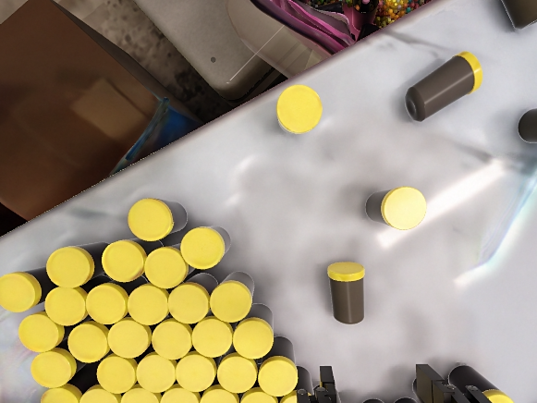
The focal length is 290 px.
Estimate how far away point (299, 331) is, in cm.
28.1
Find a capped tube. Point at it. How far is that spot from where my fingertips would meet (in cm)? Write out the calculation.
Where the fingertips would meet: pixel (375, 382), depth ≈ 17.4 cm
Capped tube: pixel (342, 284), depth ≈ 24.3 cm
Forward = object depth - fingertip depth = 24.3 - 17.4 = 6.9 cm
Right of the fingertips ≈ -0.9 cm
Down from the fingertips ≈ -4.4 cm
Total distance = √(forward² + right² + down²) = √(6.9² + (-0.9)² + (-4.4)²) = 8.2 cm
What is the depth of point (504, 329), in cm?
27.9
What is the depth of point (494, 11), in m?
0.235
